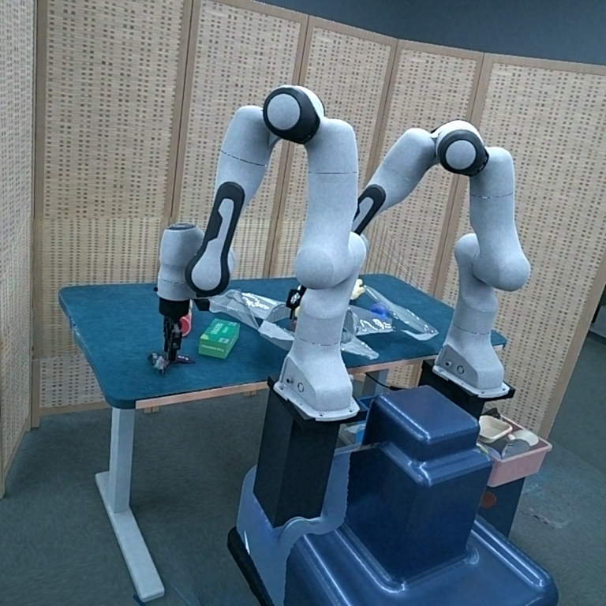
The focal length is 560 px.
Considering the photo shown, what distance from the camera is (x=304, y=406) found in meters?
1.28

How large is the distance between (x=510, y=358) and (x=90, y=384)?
1.88m

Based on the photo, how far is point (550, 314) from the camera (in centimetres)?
245.2

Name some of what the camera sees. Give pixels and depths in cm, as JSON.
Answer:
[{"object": "bag", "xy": [241, 307], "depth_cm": 171.7}, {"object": "green box", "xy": [216, 334], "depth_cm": 151.7}]

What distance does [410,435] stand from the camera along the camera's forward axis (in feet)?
4.20

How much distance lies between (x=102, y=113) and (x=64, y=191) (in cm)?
31.0

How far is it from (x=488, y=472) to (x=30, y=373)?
1.72 m

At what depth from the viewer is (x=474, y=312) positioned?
59.52 inches

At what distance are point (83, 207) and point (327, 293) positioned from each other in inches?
46.75

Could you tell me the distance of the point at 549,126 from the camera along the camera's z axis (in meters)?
2.31

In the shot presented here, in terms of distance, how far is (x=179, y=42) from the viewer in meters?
1.98

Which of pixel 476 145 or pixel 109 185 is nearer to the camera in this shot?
pixel 476 145

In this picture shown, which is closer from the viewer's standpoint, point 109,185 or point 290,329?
point 290,329

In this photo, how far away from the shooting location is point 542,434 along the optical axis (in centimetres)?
257.0

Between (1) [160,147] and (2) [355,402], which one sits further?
(1) [160,147]

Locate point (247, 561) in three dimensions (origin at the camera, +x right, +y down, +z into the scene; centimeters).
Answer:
(-16.2, 75.0, 162.1)

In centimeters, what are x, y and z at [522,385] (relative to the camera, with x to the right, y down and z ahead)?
(101.8, 38.2, 258.7)

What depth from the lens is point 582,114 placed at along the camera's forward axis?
7.306ft
